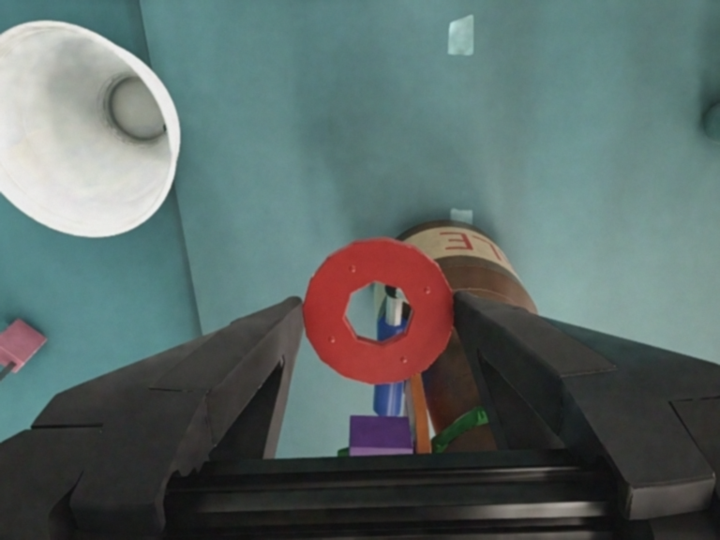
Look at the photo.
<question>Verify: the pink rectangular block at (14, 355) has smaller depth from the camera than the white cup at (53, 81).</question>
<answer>no</answer>
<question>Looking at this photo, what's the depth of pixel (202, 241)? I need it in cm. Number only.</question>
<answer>31.5</answer>
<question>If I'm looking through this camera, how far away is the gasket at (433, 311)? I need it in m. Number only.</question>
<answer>0.162</answer>
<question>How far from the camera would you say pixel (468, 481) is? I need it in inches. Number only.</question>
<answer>3.4</answer>
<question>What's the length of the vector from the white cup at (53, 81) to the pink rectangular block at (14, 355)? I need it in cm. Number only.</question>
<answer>15.6</answer>
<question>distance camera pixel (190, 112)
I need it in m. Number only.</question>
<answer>0.287</answer>
